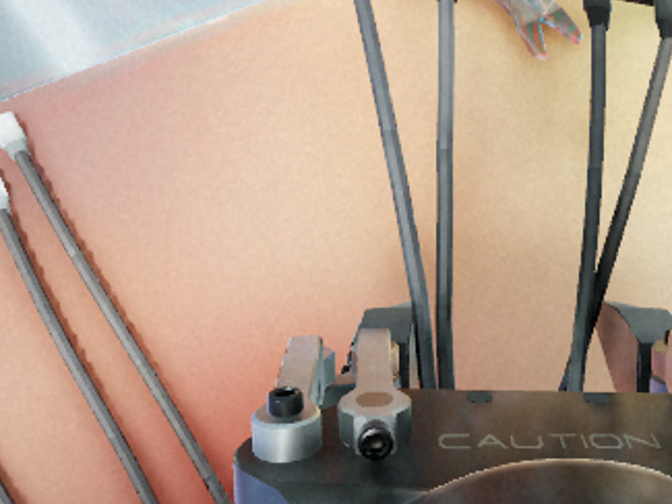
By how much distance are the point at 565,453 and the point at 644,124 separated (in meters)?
0.124

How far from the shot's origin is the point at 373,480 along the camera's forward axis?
0.111 meters

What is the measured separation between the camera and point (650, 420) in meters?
0.125

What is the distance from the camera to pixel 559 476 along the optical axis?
8.5 cm

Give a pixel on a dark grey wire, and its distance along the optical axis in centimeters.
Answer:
[381, 100], 19.1 centimeters

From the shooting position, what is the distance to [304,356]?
14.4cm

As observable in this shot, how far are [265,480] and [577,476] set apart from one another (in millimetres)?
46

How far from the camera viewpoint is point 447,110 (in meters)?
0.198

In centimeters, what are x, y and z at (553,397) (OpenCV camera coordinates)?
(3.7, 2.5, 13.6)

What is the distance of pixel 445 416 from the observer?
0.130 metres

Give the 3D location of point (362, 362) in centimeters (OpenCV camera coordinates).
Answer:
(0.5, 1.9, 13.9)

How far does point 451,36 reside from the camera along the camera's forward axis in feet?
0.658

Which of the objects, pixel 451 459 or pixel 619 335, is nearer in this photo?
pixel 451 459

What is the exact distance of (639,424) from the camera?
0.124 meters

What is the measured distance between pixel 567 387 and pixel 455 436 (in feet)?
0.304

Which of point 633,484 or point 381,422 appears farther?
point 381,422

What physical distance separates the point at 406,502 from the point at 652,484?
0.031 metres
